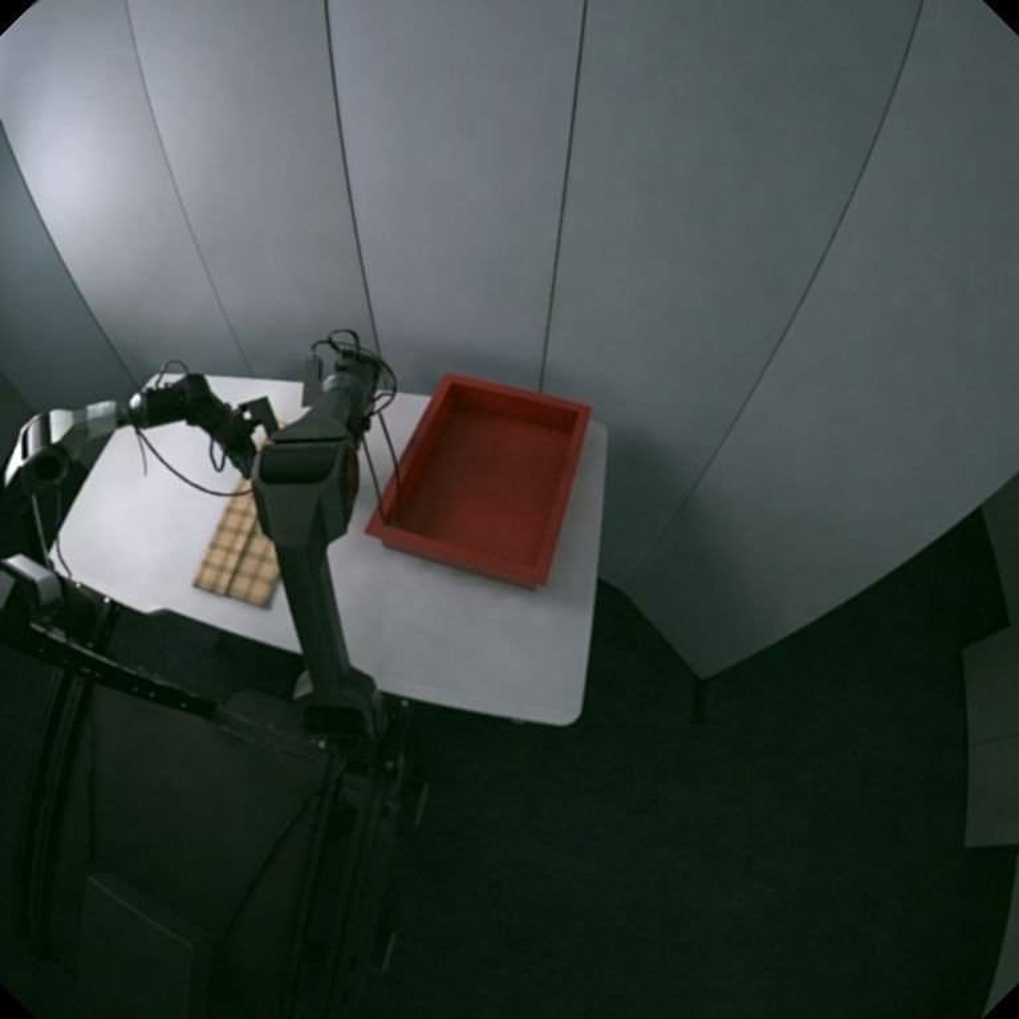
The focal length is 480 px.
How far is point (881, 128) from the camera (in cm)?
31.6
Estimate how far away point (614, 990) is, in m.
0.90
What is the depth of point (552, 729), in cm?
134.8
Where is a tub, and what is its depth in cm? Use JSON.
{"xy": [486, 447], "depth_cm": 92.5}
